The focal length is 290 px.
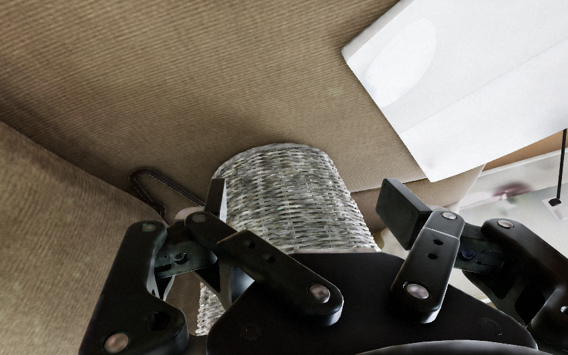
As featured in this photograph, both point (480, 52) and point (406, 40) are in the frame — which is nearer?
point (406, 40)

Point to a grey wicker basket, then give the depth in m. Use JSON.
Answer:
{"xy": [265, 153], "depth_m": 0.356}

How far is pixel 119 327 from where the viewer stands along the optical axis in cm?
6.1

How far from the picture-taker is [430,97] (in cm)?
33.8

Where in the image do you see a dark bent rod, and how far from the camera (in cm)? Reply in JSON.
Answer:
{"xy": [182, 192], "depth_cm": 39.8}

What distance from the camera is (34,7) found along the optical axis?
0.670 ft

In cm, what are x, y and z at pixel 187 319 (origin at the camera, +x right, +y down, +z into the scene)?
(-19.4, 28.2, 51.8)

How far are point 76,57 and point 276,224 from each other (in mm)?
231

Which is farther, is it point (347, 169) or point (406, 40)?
point (347, 169)

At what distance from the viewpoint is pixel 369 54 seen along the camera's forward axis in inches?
10.73

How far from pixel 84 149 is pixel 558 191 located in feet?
5.991

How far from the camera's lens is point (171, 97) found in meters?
0.283

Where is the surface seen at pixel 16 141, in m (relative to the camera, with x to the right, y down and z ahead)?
(-0.210, -0.027, 0.206)

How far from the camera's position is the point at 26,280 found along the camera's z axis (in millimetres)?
193

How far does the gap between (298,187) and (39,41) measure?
0.858 ft

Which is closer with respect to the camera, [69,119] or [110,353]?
[110,353]

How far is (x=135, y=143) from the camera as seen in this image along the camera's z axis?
1.050ft

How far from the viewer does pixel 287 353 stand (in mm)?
62

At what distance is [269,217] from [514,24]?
0.274m
